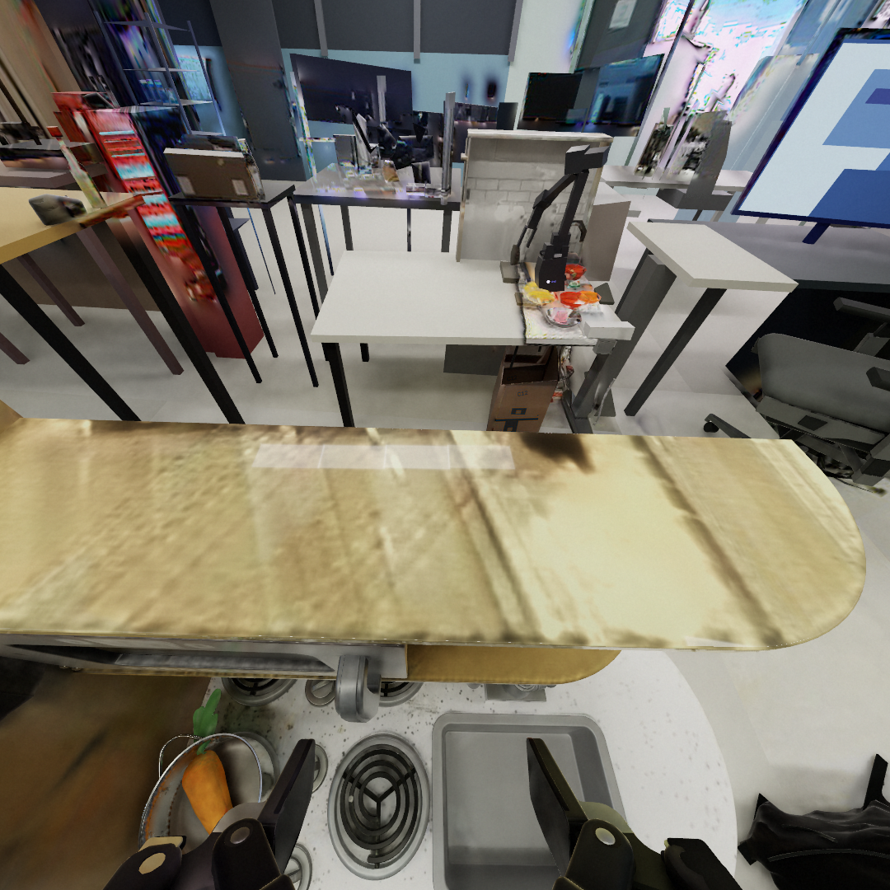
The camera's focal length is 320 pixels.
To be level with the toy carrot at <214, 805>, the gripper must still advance 27.1 cm.
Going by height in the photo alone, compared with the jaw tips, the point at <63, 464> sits higher.
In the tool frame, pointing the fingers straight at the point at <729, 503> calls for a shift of 20.9 cm to the right and 10.9 cm up.
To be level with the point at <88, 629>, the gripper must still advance 1.3 cm.
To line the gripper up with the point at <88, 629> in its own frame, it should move 16.8 cm to the left and 4.3 cm up.
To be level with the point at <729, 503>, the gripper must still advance 5.8 cm.
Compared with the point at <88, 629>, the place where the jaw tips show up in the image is lower.
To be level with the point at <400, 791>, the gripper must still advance 31.9 cm.
